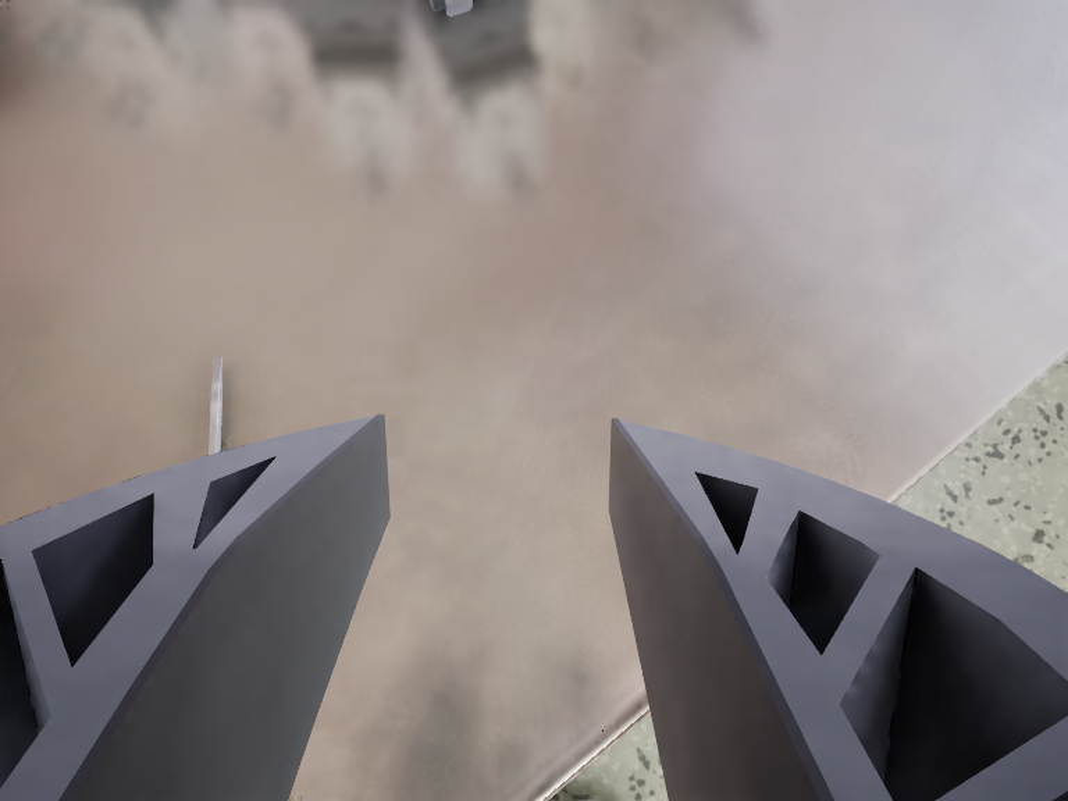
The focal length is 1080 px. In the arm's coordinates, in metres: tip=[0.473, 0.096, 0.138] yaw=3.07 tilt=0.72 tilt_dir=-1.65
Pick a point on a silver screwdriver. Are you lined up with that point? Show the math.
Silver screwdriver: pixel (216, 447)
Going straight down, the gripper lands at: (508, 625)
Offset right in the picture ≈ -0.058 m
Offset up in the picture ≈ 0.034 m
Picture right, in the arm's axes = (cos(yaw), sin(yaw)) = (cos(3.07), sin(3.07)) = (-0.997, 0.072)
Picture up, in the arm's axes = (-sin(yaw), cos(yaw)) = (-0.072, -0.997)
Move = offset right × picture right + offset up × picture up = -0.058 × (-0.997, 0.072) + 0.034 × (-0.072, -0.997) = (0.055, -0.038) m
Target = tip + move = (0.473, 0.096) + (0.055, -0.038) = (0.528, 0.058) m
Distance to move = √(0.055² + (-0.038)²) = 0.067 m
Lined up (within 0.02 m)? 0.067 ≥ 0.02, so no
